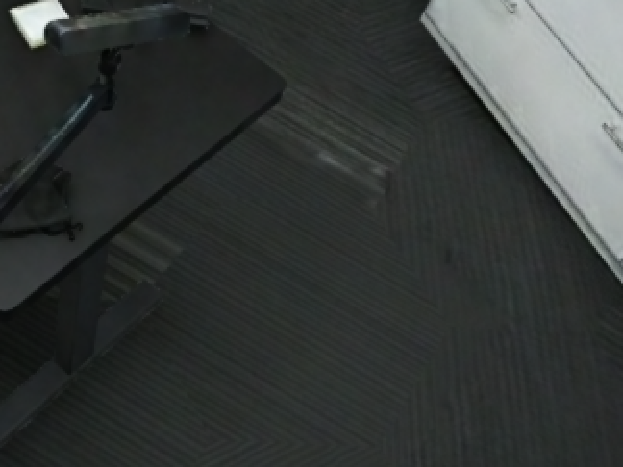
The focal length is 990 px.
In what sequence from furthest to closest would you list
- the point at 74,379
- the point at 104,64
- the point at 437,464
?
the point at 437,464 > the point at 74,379 > the point at 104,64

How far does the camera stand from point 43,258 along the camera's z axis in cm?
129.4

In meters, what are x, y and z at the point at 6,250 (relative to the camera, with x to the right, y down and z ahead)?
(-0.402, 0.023, 1.286)

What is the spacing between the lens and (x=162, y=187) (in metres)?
1.401

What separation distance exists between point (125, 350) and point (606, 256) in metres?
1.281

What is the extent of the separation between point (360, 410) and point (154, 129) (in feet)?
3.344

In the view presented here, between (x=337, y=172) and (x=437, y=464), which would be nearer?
(x=437, y=464)

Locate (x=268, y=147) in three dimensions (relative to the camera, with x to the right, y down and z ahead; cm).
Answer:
(-11.3, -22.5, 256.4)

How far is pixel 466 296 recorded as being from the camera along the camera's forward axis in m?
2.470

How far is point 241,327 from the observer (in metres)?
2.272

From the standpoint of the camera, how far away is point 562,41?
2.494 metres

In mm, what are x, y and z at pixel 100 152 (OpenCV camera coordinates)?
(-303, -116, 1407)

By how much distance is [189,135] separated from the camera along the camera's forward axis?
1.462 meters

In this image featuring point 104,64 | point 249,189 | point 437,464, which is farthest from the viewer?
point 249,189

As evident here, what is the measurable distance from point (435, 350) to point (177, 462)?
676 millimetres

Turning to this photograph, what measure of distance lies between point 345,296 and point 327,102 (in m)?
0.597

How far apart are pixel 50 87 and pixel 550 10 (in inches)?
58.12

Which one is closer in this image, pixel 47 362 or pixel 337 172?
pixel 47 362

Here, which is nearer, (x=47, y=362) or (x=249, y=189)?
(x=47, y=362)

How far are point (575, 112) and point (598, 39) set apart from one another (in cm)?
21.6

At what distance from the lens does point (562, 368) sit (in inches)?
95.66

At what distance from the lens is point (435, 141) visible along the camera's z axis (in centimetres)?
271.4

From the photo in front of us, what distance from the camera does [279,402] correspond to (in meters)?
2.200
